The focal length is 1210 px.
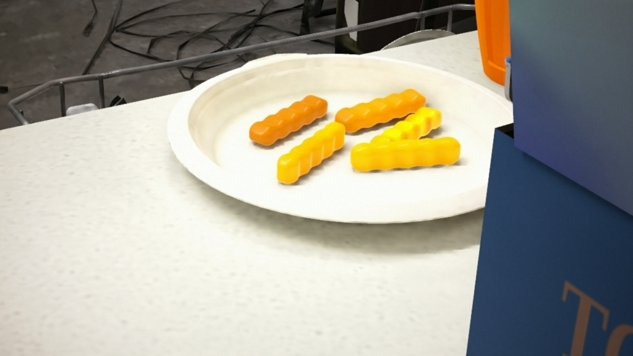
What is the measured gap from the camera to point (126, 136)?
594 mm

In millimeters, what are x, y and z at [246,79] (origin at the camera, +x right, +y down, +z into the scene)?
(-36, -51, 624)

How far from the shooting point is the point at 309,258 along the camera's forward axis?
50.2cm

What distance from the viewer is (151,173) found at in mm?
562

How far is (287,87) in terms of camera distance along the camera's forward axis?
635 mm

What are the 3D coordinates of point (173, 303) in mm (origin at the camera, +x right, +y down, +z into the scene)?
(-55, 48, 469)

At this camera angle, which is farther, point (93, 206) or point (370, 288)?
point (93, 206)

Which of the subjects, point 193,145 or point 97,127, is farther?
point 97,127

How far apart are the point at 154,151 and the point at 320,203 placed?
113 millimetres

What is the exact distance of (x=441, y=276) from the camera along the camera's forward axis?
0.495m

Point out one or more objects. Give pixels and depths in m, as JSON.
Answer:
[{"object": "toy fry", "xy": [373, 112], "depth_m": 0.605}, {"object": "dishwasher rack", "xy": [88, 108], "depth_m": 1.015}]

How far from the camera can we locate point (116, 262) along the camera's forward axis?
19.41 inches

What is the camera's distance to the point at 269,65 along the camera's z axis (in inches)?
24.92

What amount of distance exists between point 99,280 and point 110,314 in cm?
2.4

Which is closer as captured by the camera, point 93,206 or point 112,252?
point 112,252

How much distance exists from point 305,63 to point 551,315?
0.409 metres

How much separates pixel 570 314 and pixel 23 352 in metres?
0.254

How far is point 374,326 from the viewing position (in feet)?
1.514
